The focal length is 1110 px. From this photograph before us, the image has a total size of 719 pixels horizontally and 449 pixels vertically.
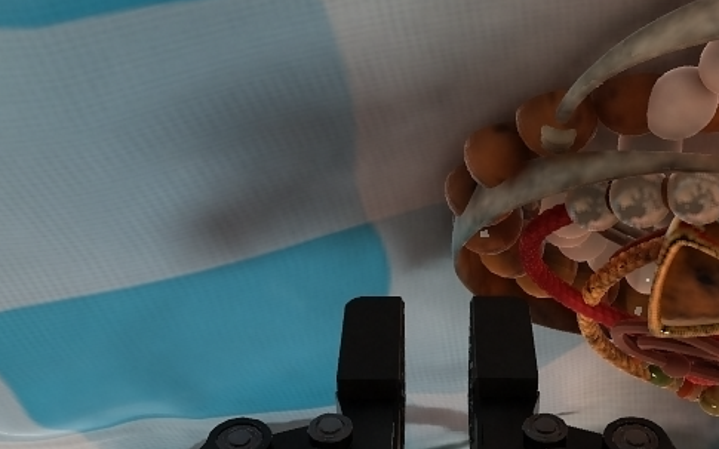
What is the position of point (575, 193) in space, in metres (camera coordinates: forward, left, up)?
(0.141, -0.028, 0.004)

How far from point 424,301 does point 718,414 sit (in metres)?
0.055

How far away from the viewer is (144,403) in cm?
19.2

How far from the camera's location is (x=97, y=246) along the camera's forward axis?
148 mm

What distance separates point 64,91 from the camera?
12.0 cm

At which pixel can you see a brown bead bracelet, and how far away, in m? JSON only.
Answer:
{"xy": [489, 165], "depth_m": 0.143}

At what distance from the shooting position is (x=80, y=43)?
116 millimetres

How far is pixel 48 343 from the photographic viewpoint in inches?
6.56

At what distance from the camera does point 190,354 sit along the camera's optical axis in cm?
17.8

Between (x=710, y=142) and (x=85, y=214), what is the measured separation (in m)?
0.084

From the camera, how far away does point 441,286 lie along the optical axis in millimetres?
180

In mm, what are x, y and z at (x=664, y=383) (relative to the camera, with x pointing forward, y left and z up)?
(187, -52, -27)

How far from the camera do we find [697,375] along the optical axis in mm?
170

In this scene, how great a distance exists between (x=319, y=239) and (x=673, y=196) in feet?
0.170

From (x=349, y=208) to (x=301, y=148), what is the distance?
0.019 meters

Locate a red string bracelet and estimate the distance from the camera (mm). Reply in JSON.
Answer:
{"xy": [544, 274], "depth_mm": 159}
